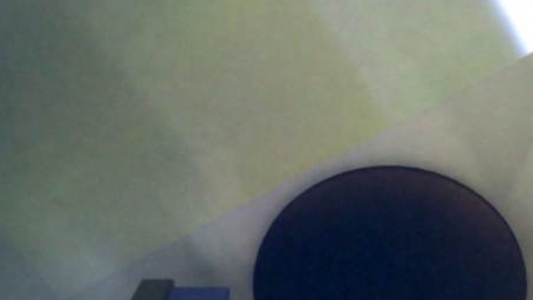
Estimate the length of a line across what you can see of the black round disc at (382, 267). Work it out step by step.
Actual size ~ 4.1 cm
Edge pixels: (254, 267), (524, 267)
Apparent size = 524 - 254 = 270 px
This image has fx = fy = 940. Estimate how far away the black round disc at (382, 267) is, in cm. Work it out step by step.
Depth = focal length * actual size / apparent size = 940 * 4.1 / 270 = 14.3 cm
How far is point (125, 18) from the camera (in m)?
0.130
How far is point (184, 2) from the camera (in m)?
0.129
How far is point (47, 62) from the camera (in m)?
0.132
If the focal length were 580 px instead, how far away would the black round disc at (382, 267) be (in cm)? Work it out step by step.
Depth = focal length * actual size / apparent size = 580 * 4.1 / 270 = 8.8 cm
